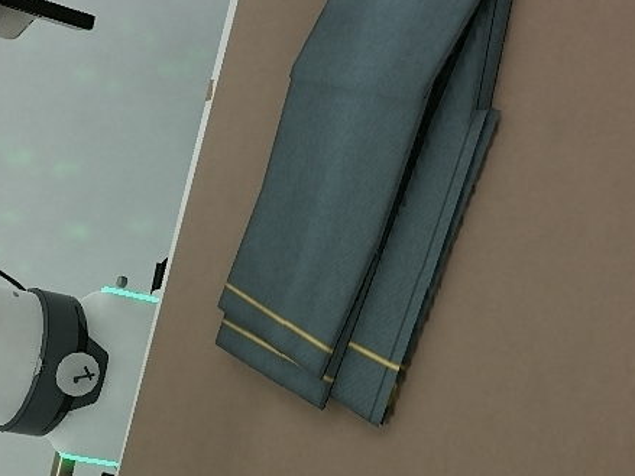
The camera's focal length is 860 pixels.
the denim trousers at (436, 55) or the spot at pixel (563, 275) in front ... the spot at pixel (563, 275)
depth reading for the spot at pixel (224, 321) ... 20.9 inches
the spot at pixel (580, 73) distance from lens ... 14.8 inches
